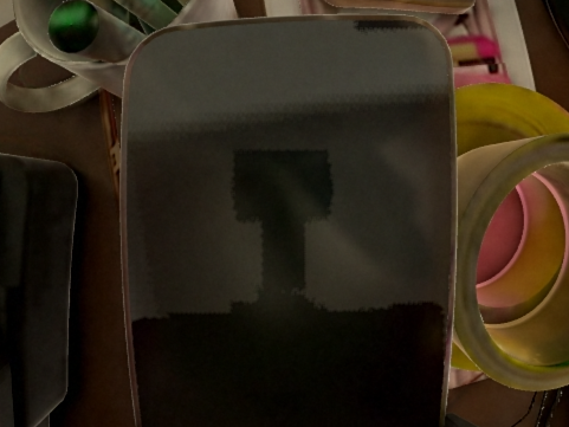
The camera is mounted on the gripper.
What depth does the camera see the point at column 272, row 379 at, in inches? Estimated at 3.8 inches.
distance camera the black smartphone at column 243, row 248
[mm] Close to 95 millimeters.
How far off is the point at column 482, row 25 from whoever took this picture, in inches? The point at column 482, row 25 sits about 9.0 inches away.
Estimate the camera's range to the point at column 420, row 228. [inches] Somewhere near 3.8 inches.
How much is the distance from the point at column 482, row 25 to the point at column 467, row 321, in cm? About 17.9 centimeters.
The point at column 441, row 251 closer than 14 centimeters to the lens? yes
